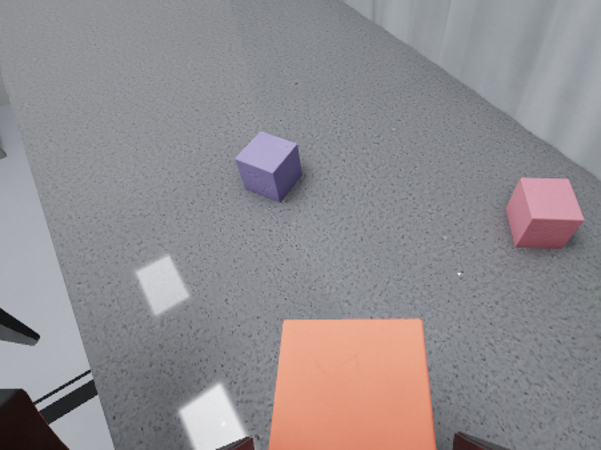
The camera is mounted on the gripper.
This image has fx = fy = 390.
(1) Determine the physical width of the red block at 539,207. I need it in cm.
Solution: 8.0 centimeters.
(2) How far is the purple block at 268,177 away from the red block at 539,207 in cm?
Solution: 29.0 centimeters.
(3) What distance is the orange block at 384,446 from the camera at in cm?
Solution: 12.6 centimeters.
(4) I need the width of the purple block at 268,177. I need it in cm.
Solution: 8.0 centimeters.
